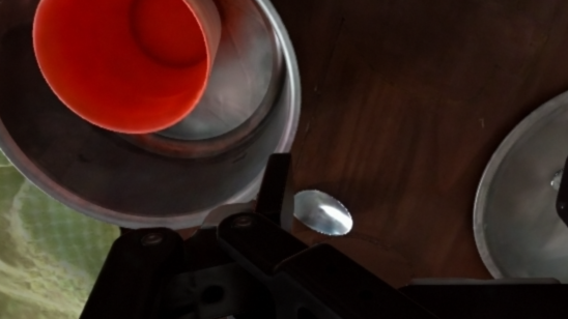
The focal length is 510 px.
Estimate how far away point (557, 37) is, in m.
0.324
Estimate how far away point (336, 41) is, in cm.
31.9
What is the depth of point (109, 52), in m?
0.276
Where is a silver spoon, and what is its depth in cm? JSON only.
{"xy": [312, 201], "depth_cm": 36.0}
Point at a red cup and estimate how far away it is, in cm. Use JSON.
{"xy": [96, 27], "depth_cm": 26.6}
